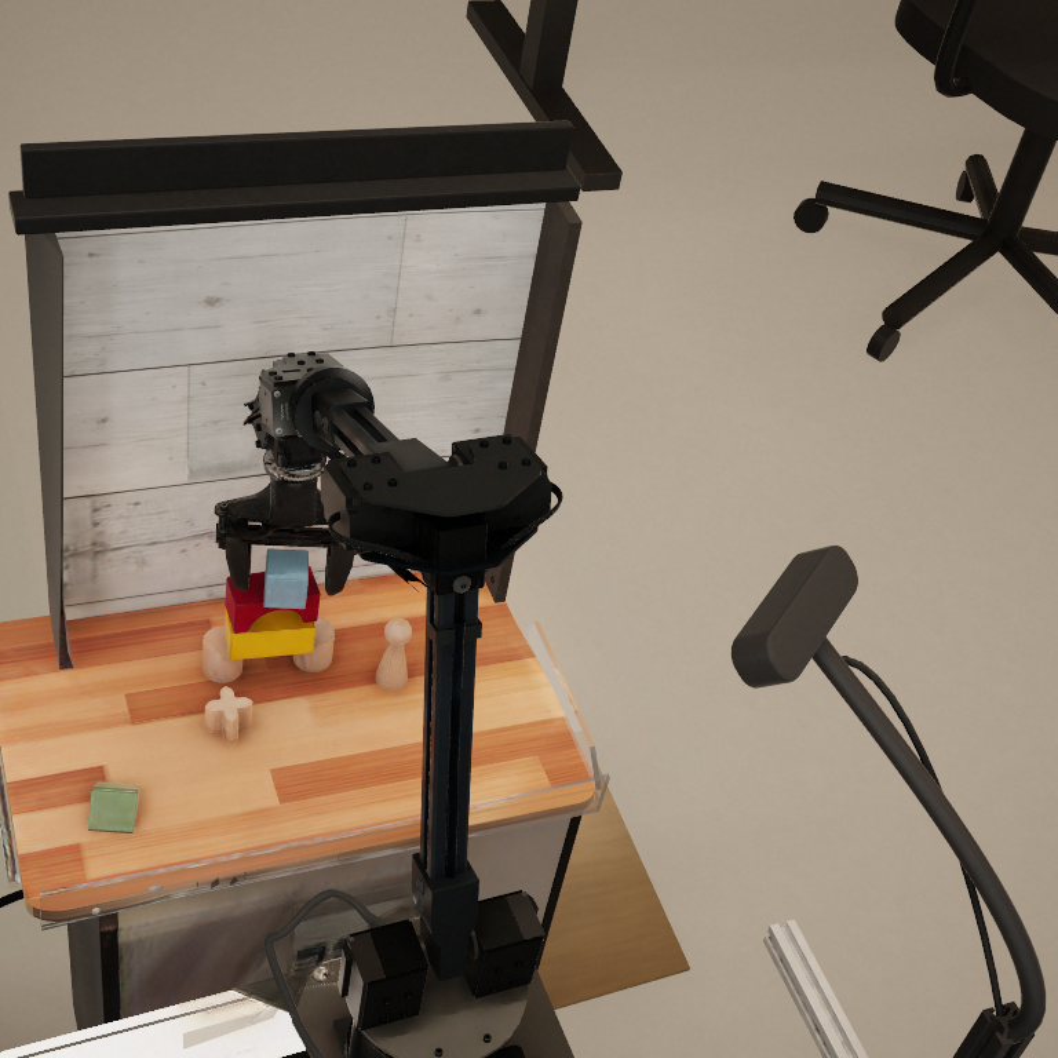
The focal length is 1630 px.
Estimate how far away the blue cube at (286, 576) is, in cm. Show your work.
Actual size: about 4.1 cm
Edges: (286, 550), (286, 608)
Size in the image = 608 - 550 = 58 px
Depth = focal length * actual size / size in the image = 1630 * 4.1 / 58 = 115.2 cm
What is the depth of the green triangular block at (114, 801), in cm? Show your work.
Actual size: about 3.4 cm
Edges: (112, 832), (116, 782)
Size in the image = sqrt((116 - 112)^2 + (832 - 782)^2) = 50 px
Depth = focal length * actual size / size in the image = 1630 * 3.4 / 50 = 110.8 cm
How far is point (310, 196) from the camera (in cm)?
100.9
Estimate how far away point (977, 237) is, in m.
2.673
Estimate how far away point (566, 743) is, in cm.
119.6
